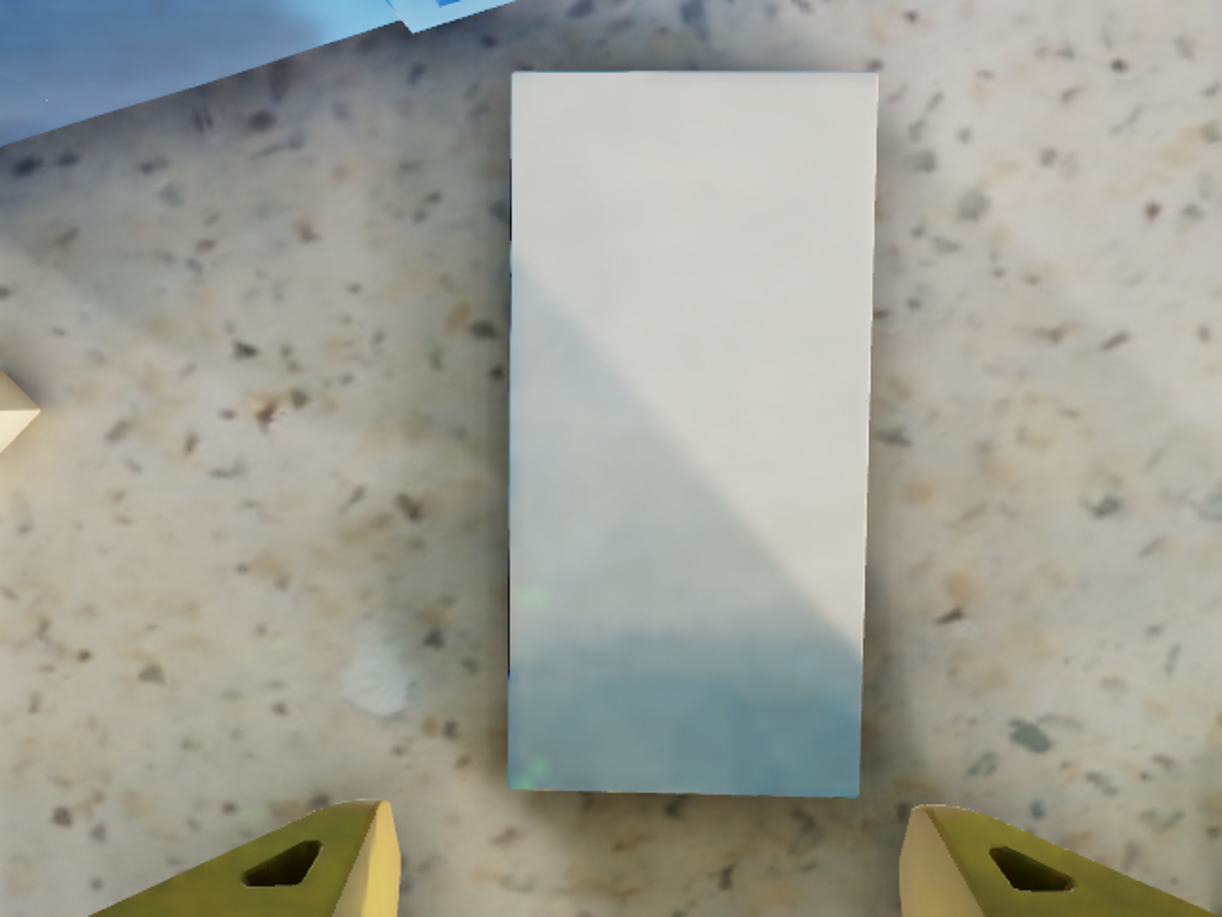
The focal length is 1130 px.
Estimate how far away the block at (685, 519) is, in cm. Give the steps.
Real size ≈ 6.4 cm
Edge pixels: (679, 792), (695, 70)
Size in pixels = √((695 - 679)² + (792 - 70)²) = 722 px
Depth = focal length × real size / size in pixels = 1130 × 6.4 / 722 = 10.0 cm
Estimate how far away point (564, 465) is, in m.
0.100
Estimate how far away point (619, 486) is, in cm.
10.0
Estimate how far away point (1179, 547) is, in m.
0.123
